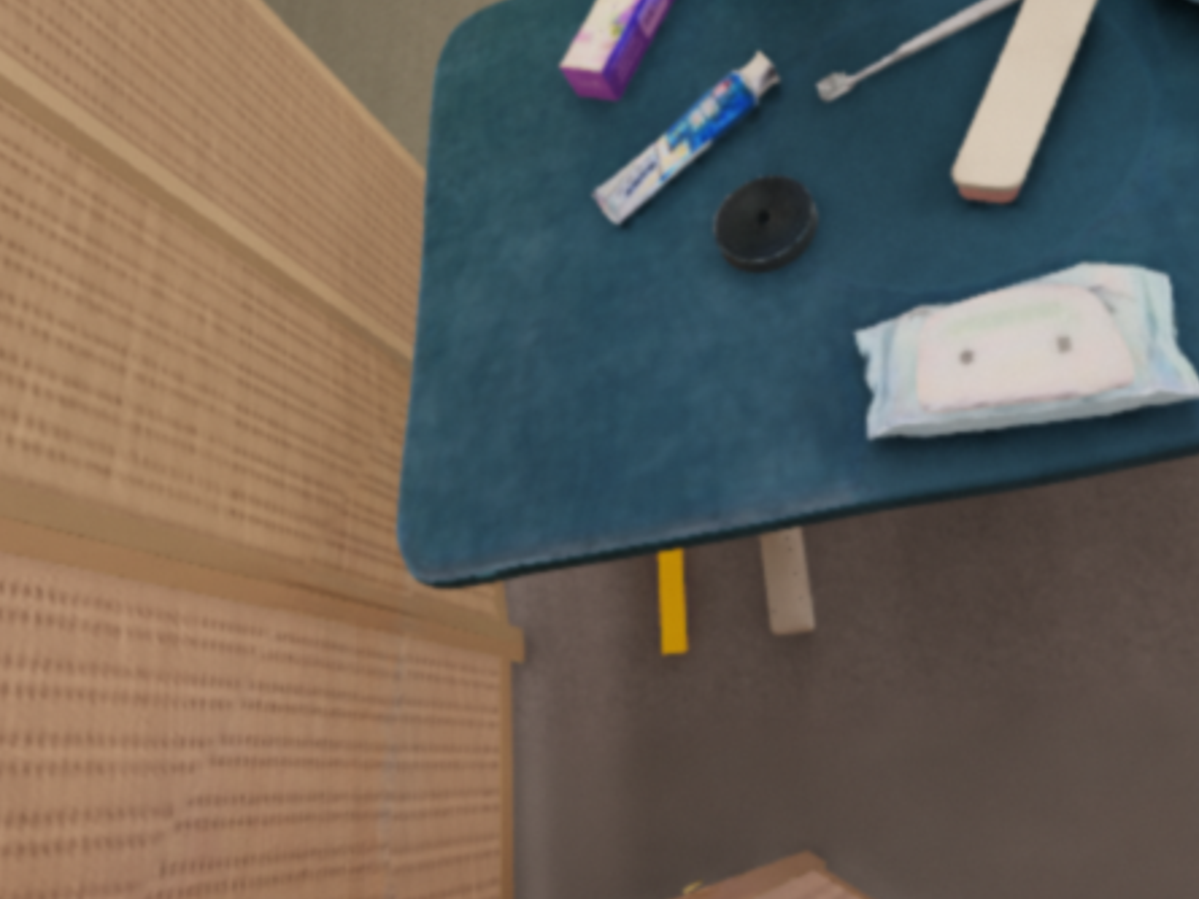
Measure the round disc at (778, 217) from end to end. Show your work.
Actual size: about 8.4 cm
Endpoints: (718, 248), (812, 201)
Size in the image = sqrt((812 - 718)^2 + (248 - 201)^2) = 105 px
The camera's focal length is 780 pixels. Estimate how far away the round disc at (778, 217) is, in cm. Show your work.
Distance from the camera = focal length * actual size / size in the image = 780 * 8.4 / 105 = 62.4 cm
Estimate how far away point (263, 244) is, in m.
1.177
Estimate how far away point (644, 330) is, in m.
0.679
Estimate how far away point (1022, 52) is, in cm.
59.9
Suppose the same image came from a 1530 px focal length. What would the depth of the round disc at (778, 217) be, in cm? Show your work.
Distance from the camera = focal length * actual size / size in the image = 1530 * 8.4 / 105 = 122.4 cm
